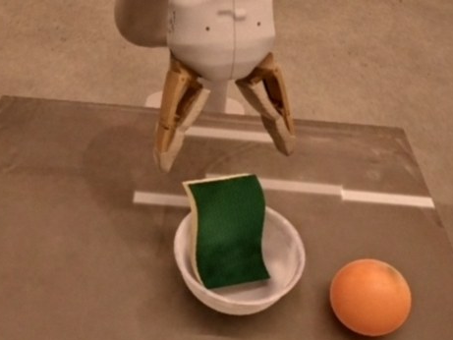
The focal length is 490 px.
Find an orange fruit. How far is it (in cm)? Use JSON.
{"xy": [382, 307], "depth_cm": 45.4}
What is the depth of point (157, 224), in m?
0.587
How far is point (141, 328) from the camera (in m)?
0.492
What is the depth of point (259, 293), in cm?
51.1
